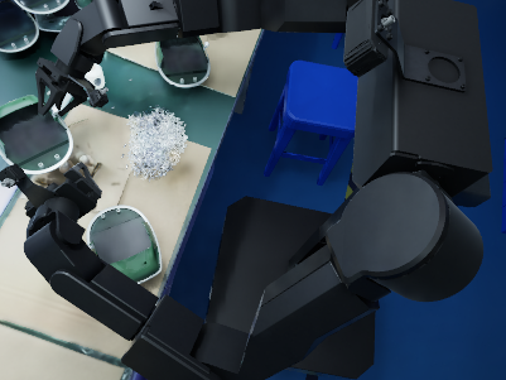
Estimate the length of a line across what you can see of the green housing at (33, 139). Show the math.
Physical size ≈ 17.5 cm
Endpoints: (13, 99), (49, 171)
Size in the image = sqrt((49 - 13)^2 + (171 - 99)^2) = 80 px
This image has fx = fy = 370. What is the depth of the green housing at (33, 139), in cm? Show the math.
Distance = focal length * physical size / size in the image = 370 * 17.5 / 80 = 80.9 cm
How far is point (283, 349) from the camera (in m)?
0.504
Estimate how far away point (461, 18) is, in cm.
48.6
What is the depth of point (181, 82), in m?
0.976
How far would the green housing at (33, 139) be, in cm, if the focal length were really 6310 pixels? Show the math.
Distance = focal length * physical size / size in the image = 6310 * 17.5 / 80 = 1380.3 cm
